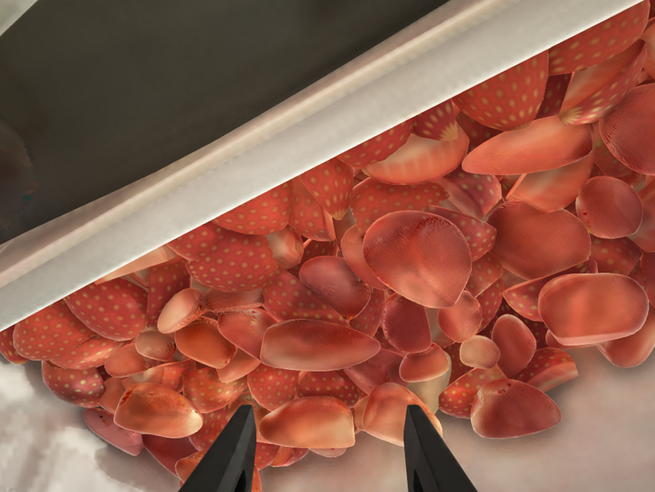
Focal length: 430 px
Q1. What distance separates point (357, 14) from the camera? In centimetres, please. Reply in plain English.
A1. It's about 15.0 cm away.

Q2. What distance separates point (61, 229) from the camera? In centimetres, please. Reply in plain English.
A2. It's about 14.3 cm away.

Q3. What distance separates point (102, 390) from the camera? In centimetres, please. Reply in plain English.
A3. It's about 16.9 cm away.

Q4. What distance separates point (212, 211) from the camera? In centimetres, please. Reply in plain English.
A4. It's about 7.2 cm away.

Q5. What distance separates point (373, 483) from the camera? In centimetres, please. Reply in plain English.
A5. It's about 17.4 cm away.

